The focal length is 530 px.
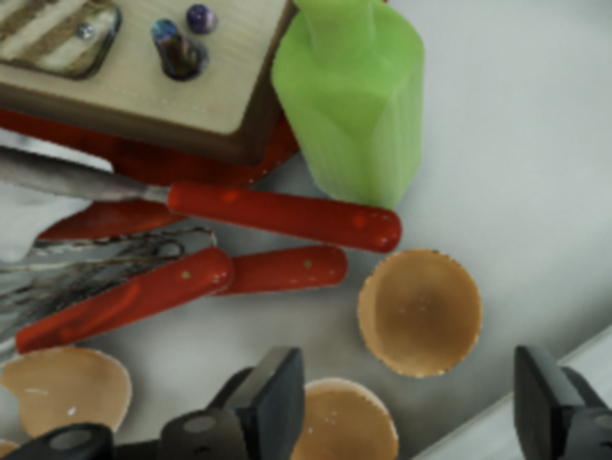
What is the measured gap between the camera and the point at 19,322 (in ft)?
0.787

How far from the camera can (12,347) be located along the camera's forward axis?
0.236 meters

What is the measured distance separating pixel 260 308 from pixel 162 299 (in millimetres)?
37

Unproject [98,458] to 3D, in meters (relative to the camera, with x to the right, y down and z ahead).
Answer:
(-0.030, 0.035, 0.088)

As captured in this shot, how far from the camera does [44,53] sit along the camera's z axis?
0.213 m

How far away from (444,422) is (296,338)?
68 millimetres

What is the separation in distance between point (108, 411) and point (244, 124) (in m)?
0.112

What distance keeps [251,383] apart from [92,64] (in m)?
0.146

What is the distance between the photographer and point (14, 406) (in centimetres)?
23.7

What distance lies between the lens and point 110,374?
0.681 feet

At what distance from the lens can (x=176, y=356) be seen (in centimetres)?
22.9

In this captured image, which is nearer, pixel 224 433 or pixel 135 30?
pixel 224 433

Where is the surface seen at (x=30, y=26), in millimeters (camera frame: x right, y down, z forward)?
(-96, -73, 217)

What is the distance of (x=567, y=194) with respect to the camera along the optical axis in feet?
0.702

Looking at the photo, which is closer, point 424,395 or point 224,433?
point 224,433

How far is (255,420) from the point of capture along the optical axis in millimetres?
100
